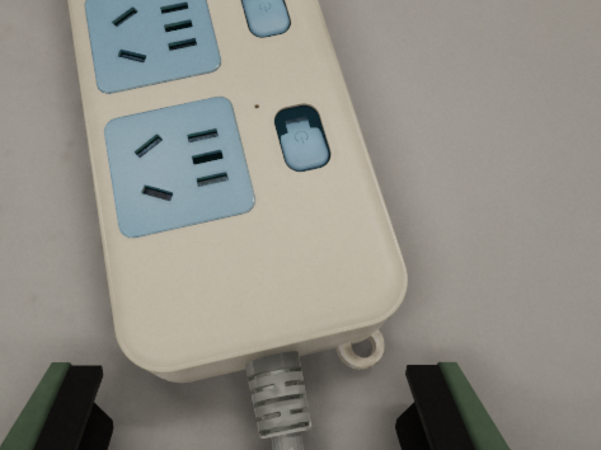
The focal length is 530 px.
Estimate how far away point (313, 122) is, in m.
0.137
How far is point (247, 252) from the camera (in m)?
0.125
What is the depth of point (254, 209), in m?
0.129
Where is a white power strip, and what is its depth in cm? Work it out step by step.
Location: (277, 168)
Endpoints: (96, 200), (370, 160)
Apparent size = √((370 − 96)² + (200 − 160)²) = 277 px
Real size ≈ 6.9 cm
Depth = focal length × real size ÷ apparent size = 530 × 6.9 ÷ 277 = 13.2 cm
